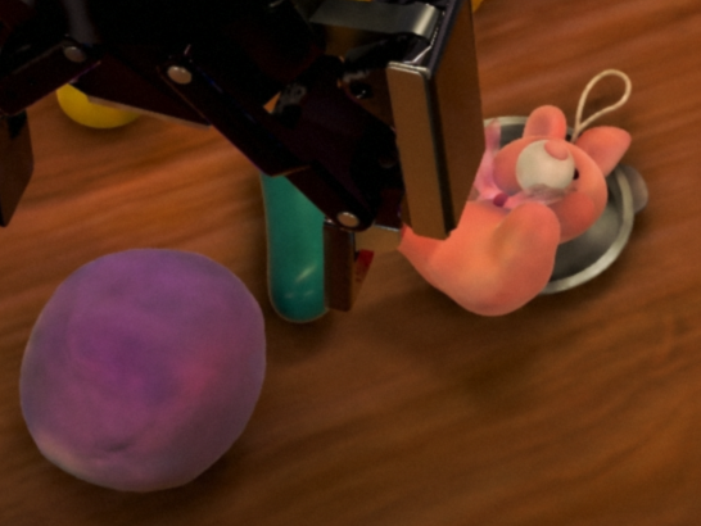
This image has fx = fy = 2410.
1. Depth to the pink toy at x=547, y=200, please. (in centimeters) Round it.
67
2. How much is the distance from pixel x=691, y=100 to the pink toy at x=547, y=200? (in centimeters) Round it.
10
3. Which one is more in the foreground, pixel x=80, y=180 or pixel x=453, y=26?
pixel x=453, y=26
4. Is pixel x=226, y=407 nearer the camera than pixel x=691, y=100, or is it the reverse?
pixel x=226, y=407
